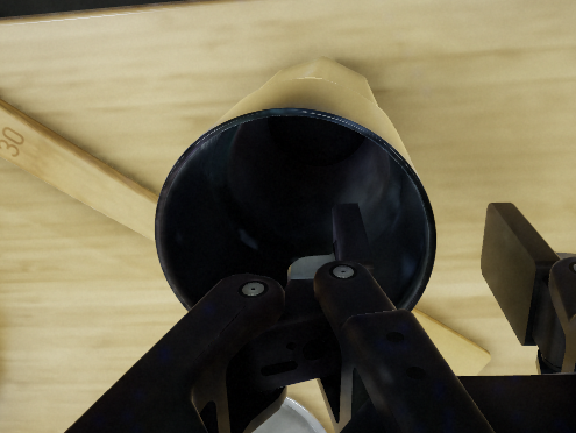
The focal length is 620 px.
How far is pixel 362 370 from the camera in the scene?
3.77 inches

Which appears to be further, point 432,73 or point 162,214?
point 432,73

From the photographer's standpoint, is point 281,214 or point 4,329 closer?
point 281,214

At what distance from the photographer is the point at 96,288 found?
1.119ft

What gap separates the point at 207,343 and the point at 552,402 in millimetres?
55

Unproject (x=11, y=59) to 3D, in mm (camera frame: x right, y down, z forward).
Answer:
(-130, -74, 291)

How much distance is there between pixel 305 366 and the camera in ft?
0.412

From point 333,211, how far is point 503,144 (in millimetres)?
152

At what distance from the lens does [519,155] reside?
28.6 centimetres

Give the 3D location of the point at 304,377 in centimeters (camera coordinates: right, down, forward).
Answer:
(0.3, 3.3, 12.7)

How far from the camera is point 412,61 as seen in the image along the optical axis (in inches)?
10.73

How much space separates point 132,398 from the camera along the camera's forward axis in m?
0.092

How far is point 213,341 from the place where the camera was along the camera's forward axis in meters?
0.105

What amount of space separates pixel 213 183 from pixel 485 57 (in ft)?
0.446

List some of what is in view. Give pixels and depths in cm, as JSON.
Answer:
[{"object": "wooden slotted spatula", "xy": [133, 197], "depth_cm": 30.1}]

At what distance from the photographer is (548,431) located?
87mm

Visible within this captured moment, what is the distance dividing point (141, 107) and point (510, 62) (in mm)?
169
